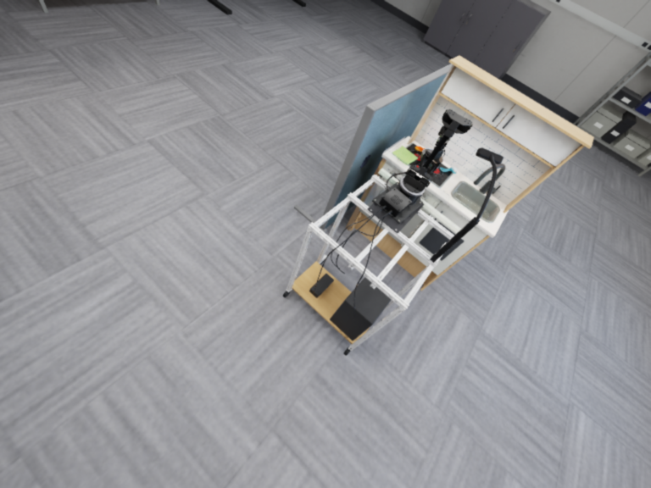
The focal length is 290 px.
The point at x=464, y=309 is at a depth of 6.1 feet.
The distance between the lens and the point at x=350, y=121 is 8.9 feet.
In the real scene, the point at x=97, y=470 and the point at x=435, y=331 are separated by 5.4 feet, point to point.
